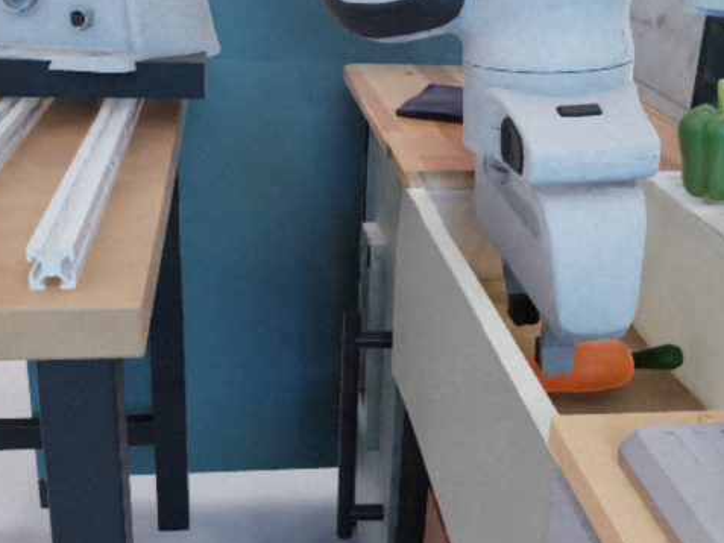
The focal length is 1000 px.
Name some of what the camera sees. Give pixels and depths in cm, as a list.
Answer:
- dark purple cloth (451, 100): 83.1 cm
- green bell pepper (721, 146): 59.3 cm

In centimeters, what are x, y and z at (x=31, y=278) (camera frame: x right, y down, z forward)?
(-14.5, 0.3, 43.8)

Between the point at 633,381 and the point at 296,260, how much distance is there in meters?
0.55

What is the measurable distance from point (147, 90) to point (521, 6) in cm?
32.1

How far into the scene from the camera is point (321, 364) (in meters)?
1.16

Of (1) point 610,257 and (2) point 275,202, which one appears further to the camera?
(2) point 275,202

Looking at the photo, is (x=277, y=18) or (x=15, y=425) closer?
(x=277, y=18)

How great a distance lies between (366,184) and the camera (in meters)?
1.03

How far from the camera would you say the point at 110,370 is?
0.45m

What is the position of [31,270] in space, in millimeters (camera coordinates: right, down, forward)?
(-147, 0, 442)

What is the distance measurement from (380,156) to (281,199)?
0.728ft

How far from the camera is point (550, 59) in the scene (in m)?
0.48

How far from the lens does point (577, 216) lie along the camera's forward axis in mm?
460

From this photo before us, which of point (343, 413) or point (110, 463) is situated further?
point (343, 413)

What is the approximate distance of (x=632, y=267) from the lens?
46.5 cm

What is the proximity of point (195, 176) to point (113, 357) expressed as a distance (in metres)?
0.64

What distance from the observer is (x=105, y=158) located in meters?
0.57

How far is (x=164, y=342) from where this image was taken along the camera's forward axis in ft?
3.47
